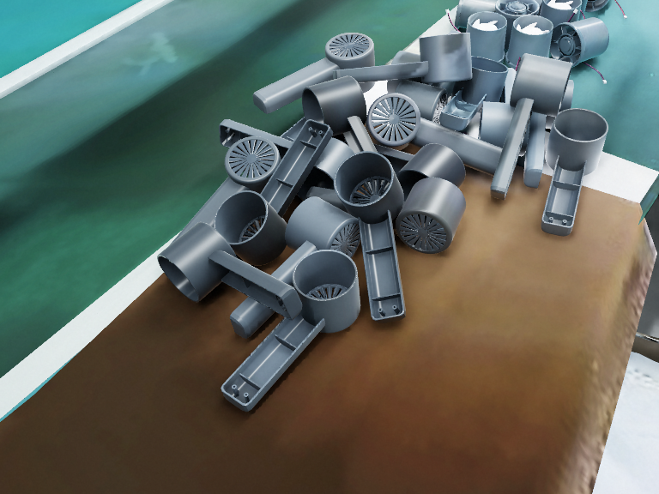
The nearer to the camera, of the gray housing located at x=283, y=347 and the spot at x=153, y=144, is the gray housing located at x=283, y=347.
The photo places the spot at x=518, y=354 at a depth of 67.5 cm.
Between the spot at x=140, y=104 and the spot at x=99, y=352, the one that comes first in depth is the spot at x=99, y=352.
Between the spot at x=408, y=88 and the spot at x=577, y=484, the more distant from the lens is the spot at x=408, y=88.
